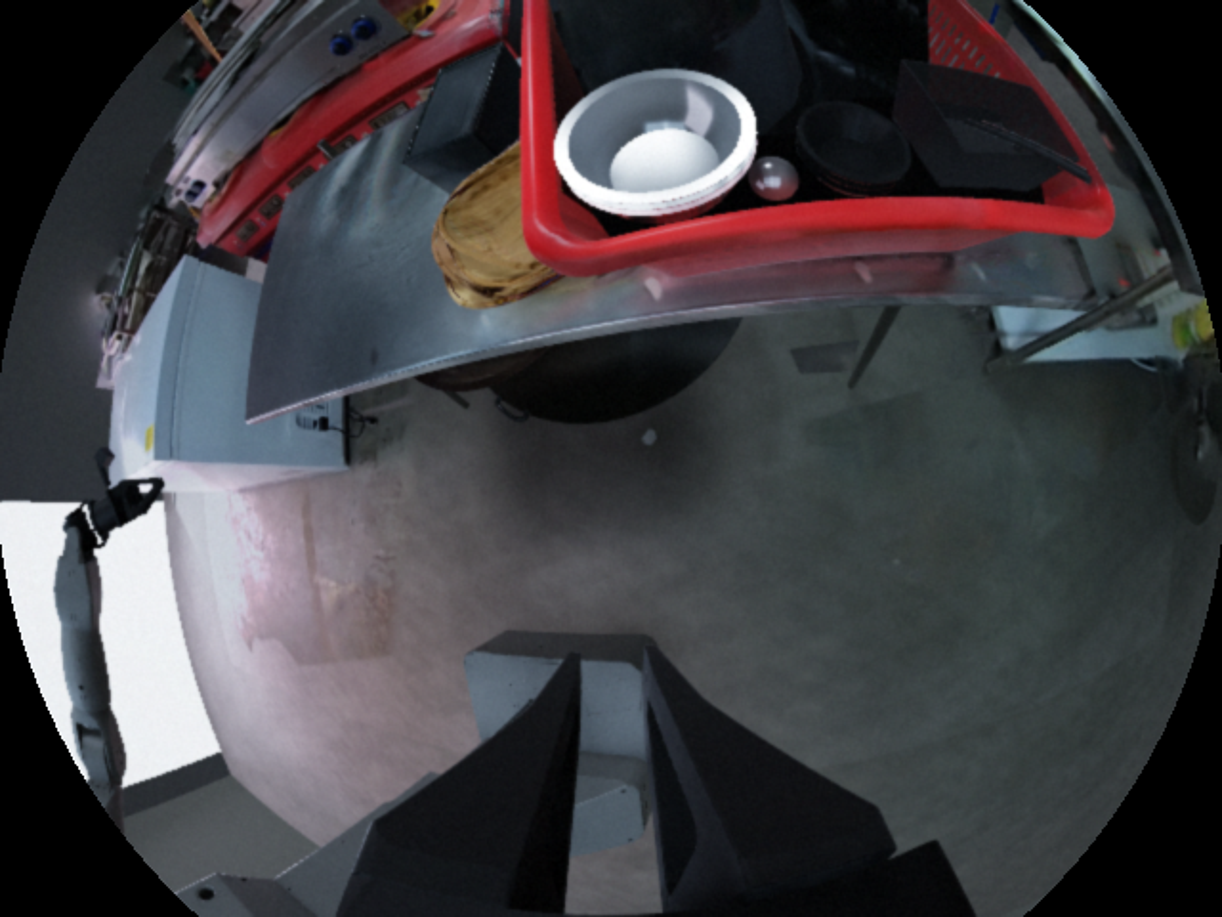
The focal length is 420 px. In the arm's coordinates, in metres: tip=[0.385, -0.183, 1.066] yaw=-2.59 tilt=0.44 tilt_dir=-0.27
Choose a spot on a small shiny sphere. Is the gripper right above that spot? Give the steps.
Small shiny sphere: pixel (781, 180)
Where the gripper would land: (723, 494)
Error right in the picture: about 0.067 m
Error up in the picture: about 0.222 m
Picture right, in the arm's axes = (cos(yaw), sin(yaw)) = (cos(-2.59), sin(-2.59)) = (-0.852, -0.524)
Picture up, in the arm's axes = (-sin(yaw), cos(yaw)) = (0.524, -0.852)
Move = error right * picture right + error up * picture up = 0.067 * (-0.852, -0.524) + 0.222 * (0.524, -0.852) = (0.059, -0.224) m
Target = tip + move = (0.385, -0.183) + (0.059, -0.224) = (0.444, -0.407) m
Distance to move = sqrt(0.059^2 + (-0.224)^2) = 0.232 m
Lined up (within 0.02 m)? 0.232 >= 0.02, so no
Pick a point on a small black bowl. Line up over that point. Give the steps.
Small black bowl: pixel (825, 134)
Where the gripper would land: (723, 494)
Error right in the picture: about 0.105 m
Error up in the picture: about 0.266 m
Picture right, in the arm's axes = (cos(yaw), sin(yaw)) = (cos(-2.59), sin(-2.59)) = (-0.852, -0.524)
Picture up, in the arm's axes = (-sin(yaw), cos(yaw)) = (0.524, -0.852)
Move = error right * picture right + error up * picture up = 0.105 * (-0.852, -0.524) + 0.266 * (0.524, -0.852) = (0.050, -0.282) m
Target = tip + move = (0.385, -0.183) + (0.050, -0.282) = (0.435, -0.465) m
Distance to move = sqrt(0.050^2 + (-0.282)^2) = 0.286 m
Lined up to begin with (within 0.02 m)? 0.286 >= 0.02, so no
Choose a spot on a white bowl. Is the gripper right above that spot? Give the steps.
White bowl: pixel (655, 117)
Where the gripper would land: (723, 494)
Error right in the picture: about -0.006 m
Error up in the picture: about 0.288 m
Picture right, in the arm's axes = (cos(yaw), sin(yaw)) = (cos(-2.59), sin(-2.59)) = (-0.852, -0.524)
Picture up, in the arm's axes = (-sin(yaw), cos(yaw)) = (0.524, -0.852)
Move = error right * picture right + error up * picture up = -0.006 * (-0.852, -0.524) + 0.288 * (0.524, -0.852) = (0.156, -0.242) m
Target = tip + move = (0.385, -0.183) + (0.156, -0.242) = (0.541, -0.425) m
Distance to move = sqrt(0.156^2 + (-0.242)^2) = 0.288 m
Lined up (within 0.02 m)? 0.288 >= 0.02, so no
